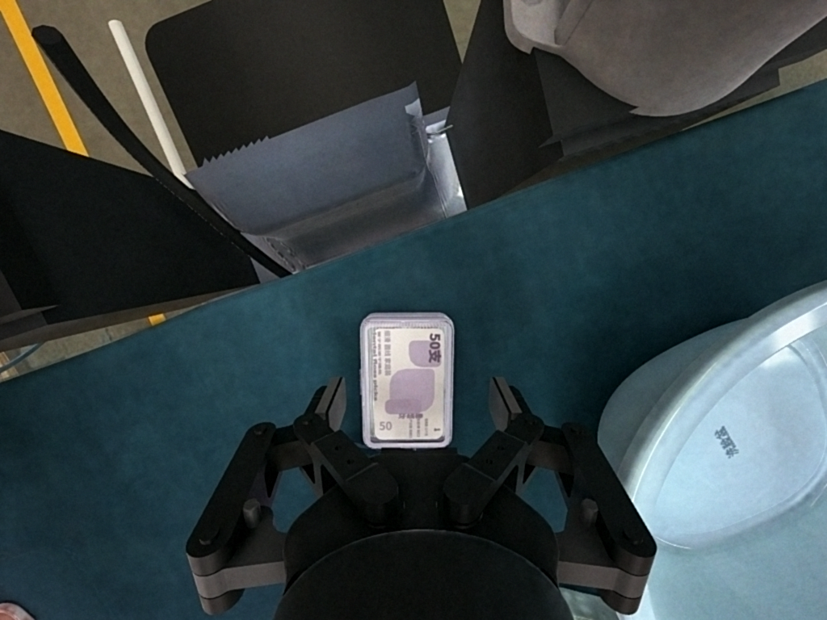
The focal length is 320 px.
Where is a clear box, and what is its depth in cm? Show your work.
Pixel: (409, 398)
Edge pixels: (360, 381), (453, 381)
Size in the image = 453 - 360 = 93 px
True size ~ 5.8 cm
Distance from the camera = focal length * true size / size in the image = 320 * 5.8 / 93 = 20.0 cm
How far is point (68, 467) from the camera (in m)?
0.234
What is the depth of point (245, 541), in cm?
10.2
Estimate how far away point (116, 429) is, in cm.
23.0
